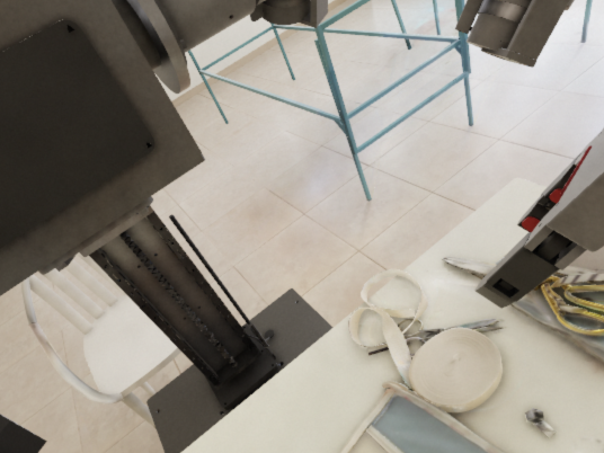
distance camera the gold handled scissors seen at (553, 302)
Measure in cm. Reply in plain English. Approximately 55.4 centimeters.
distance camera the white chair seen at (118, 353)
Measure in cm. Reply in plain English. Approximately 130.6 centimeters.
distance camera the metal scissors seen at (479, 328)
Measure in cm. Reply in plain English. Approximately 58.2 centimeters.
distance camera the small metallic fastener seen at (536, 417)
Measure in cm. Reply in plain English. Approximately 47.4 centimeters.
distance camera the spot at (578, 272)
Measure in cm. Reply in plain English. Approximately 58.0 centimeters.
distance camera the spot at (490, 1)
Measure in cm. Reply in plain English. Approximately 45.1 centimeters.
